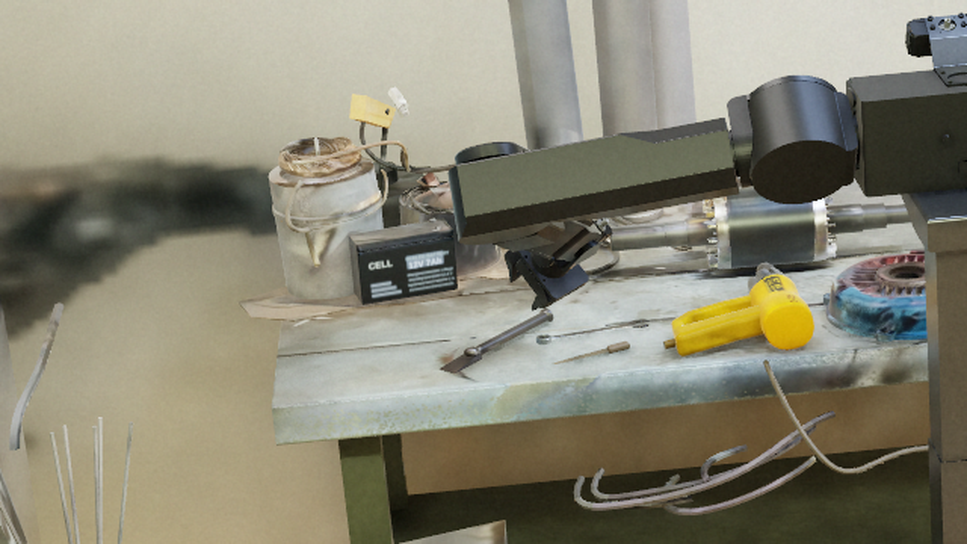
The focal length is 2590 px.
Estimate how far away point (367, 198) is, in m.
3.942
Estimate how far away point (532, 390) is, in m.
3.568
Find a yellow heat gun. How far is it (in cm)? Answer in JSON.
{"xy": [795, 325], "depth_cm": 356.6}
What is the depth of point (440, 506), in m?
4.543
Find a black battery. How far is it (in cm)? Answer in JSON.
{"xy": [392, 257], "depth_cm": 388.6}
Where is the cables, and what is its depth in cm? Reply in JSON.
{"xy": [668, 488], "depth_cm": 359.2}
